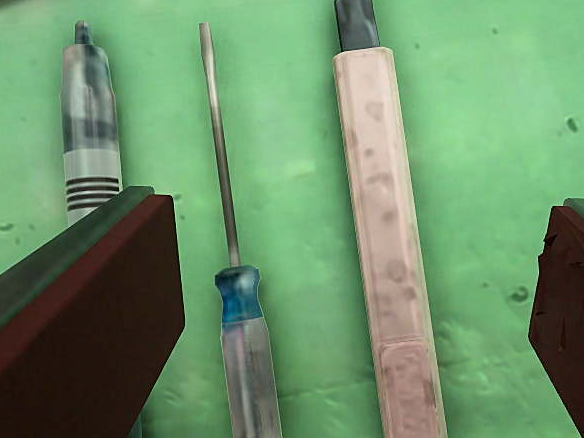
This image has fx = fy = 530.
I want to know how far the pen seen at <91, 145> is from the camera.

About 5.8 in

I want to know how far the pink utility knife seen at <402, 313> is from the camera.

About 5.4 in

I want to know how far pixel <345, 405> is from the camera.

About 5.8 in

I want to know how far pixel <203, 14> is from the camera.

About 6.3 in

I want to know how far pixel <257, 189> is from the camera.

About 6.1 in

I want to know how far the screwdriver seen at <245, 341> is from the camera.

About 5.5 in

